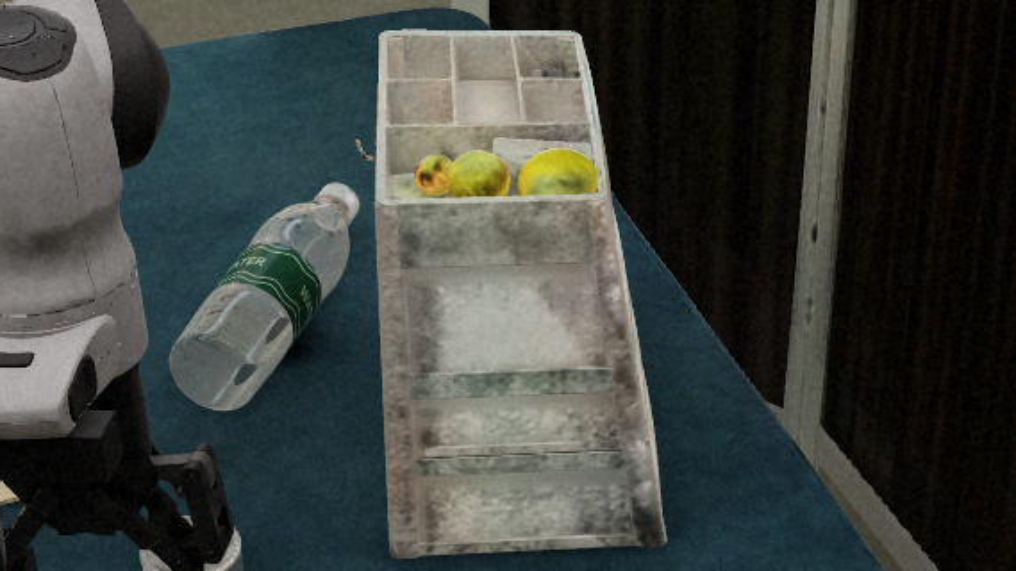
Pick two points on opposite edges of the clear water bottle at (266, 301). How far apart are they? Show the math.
Actual size ≈ 6.4 cm
Endpoints: (227, 272), (303, 329)
Apparent size = √((303 − 227)² + (329 − 272)²) = 95 px
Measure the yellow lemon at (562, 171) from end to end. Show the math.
Actual size ≈ 4.1 cm
Endpoints: (519, 173), (596, 170)
Apparent size = √((596 − 519)² + (173 − 170)²) = 77 px
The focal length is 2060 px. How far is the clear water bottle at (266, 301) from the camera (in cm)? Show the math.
Distance = focal length × actual size ÷ apparent size = 2060 × 6.4 ÷ 95 = 138.8 cm
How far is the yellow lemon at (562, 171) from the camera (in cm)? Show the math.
Distance = focal length × actual size ÷ apparent size = 2060 × 4.1 ÷ 77 = 109.7 cm
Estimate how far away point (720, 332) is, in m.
2.43
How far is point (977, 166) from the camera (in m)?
1.92
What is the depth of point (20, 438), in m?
0.96
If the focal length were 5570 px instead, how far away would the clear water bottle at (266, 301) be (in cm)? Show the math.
Distance = focal length × actual size ÷ apparent size = 5570 × 6.4 ÷ 95 = 375.2 cm
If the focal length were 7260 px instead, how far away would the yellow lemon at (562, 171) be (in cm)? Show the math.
Distance = focal length × actual size ÷ apparent size = 7260 × 4.1 ÷ 77 = 386.6 cm
